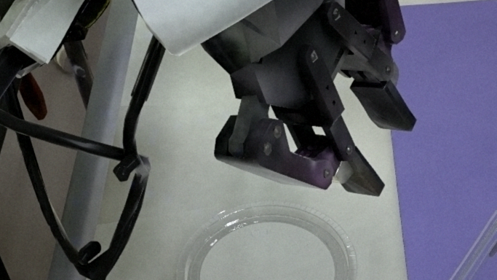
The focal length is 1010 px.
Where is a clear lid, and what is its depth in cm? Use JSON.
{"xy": [281, 243], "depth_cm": 71.9}
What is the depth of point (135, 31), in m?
0.928
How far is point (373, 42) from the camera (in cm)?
48.8
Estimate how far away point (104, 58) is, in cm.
91.9
